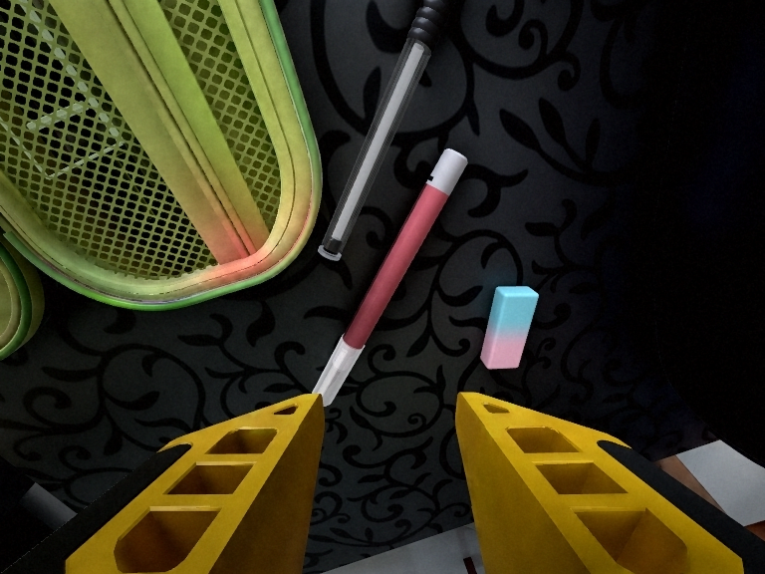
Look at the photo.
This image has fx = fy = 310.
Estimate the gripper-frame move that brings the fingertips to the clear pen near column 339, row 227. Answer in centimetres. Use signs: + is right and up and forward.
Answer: -2.0, 3.9, 6.0
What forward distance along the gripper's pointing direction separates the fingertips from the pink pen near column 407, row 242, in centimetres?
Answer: 6.3
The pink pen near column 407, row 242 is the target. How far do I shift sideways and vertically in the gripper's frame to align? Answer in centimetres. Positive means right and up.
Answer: 1.0, 3.2
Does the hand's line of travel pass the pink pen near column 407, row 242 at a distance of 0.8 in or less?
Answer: No
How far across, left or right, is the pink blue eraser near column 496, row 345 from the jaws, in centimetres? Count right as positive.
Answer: 6.0
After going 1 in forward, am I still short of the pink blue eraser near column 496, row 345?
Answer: Yes
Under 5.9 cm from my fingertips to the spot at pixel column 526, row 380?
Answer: No
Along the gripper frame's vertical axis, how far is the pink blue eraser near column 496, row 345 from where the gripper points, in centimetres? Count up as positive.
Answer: -2.8
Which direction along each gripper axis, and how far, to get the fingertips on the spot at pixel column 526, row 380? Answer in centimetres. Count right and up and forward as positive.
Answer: 9.1, -6.7, 8.5
